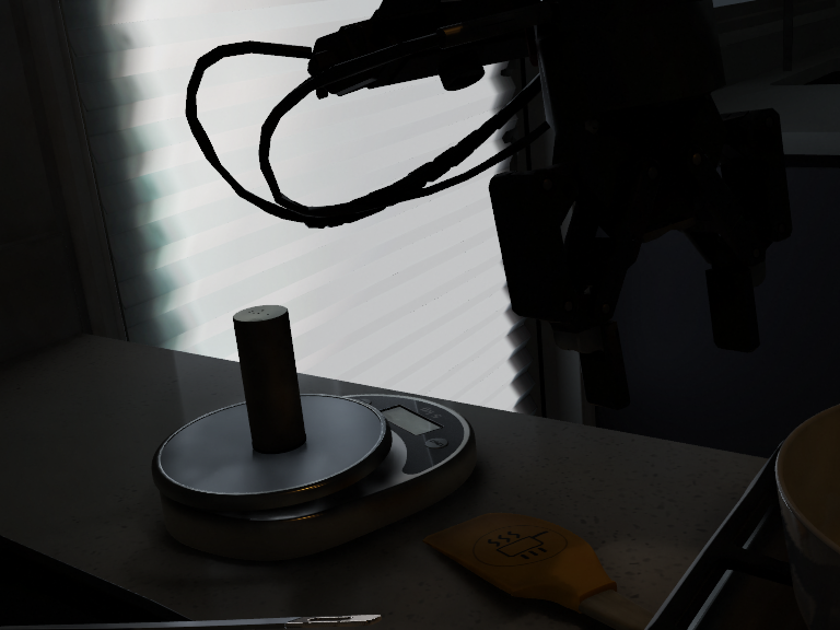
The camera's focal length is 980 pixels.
Q: Could you tell me the width of the salt shaker in cm?
A: 3.1 cm
Q: Longest side of the salt shaker — how long in cm?
A: Around 8.7 cm, longest side.
Q: Checking: how far is the yellow spatula from my camera right now in cm?
A: I'd estimate 51.2 cm.
Q: how far away is the yellow spatula at (489, 545) from the silver kitchen scale at (294, 506)
[cm]
A: About 10.9 cm.
